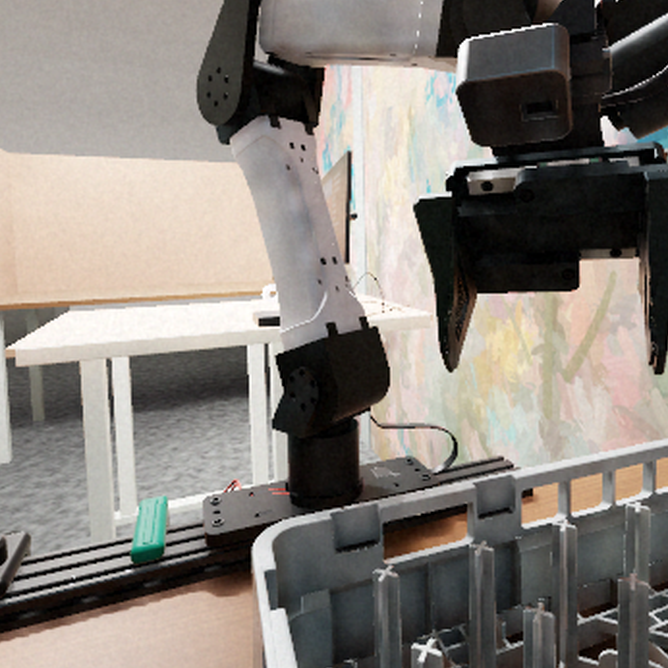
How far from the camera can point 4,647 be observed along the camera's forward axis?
41.0 centimetres

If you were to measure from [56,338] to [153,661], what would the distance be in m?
1.268

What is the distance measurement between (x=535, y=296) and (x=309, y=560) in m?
0.999

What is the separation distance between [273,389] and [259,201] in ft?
3.852

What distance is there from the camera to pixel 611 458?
35.4 centimetres

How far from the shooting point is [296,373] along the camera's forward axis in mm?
437

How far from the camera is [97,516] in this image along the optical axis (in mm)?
1541

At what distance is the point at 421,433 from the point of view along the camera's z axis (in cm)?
199.5

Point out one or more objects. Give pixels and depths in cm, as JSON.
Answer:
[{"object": "grey dishwasher rack", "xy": [352, 622], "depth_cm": 33.9}]

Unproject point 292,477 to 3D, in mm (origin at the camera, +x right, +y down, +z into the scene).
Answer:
(-25, 114, 476)

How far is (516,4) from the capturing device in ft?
0.852

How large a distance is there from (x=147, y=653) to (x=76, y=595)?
7.9 centimetres

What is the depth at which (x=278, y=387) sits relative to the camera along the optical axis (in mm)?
1598

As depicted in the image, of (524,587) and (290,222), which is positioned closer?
(524,587)

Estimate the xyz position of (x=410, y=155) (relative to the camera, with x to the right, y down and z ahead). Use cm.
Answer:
(31.1, -69.1, 186.1)

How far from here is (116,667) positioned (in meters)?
0.378
